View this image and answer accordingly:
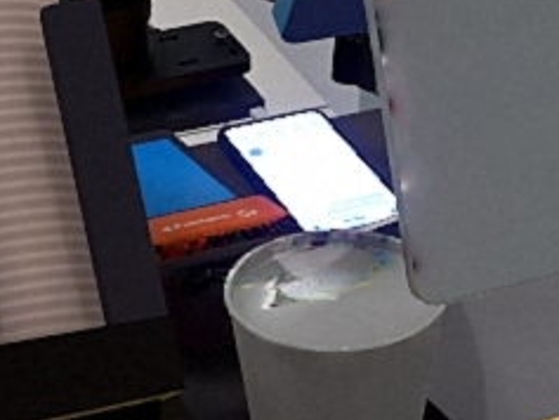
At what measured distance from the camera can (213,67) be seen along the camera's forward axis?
1.778 metres

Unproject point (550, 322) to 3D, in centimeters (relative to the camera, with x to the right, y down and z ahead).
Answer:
(13.3, 5.5, 123.1)

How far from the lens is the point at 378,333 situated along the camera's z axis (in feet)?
4.098

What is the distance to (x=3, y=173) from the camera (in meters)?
1.060

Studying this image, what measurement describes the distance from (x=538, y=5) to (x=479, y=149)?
0.214ft

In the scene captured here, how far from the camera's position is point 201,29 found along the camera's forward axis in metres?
1.828

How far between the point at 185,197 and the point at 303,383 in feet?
0.719

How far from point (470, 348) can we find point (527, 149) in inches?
10.46

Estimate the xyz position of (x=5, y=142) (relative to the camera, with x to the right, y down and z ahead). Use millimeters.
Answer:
(-114, -28, 1064)

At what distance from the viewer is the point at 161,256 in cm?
134.9

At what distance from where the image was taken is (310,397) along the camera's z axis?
1.248 metres

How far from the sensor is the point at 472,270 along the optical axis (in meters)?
1.043

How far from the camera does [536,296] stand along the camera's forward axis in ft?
4.066

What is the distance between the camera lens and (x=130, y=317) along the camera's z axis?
3.434ft

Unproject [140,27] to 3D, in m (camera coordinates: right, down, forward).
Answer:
(-0.096, -0.127, 1.748)

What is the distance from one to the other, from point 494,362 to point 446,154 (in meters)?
0.266

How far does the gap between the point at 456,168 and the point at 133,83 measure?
0.746 meters
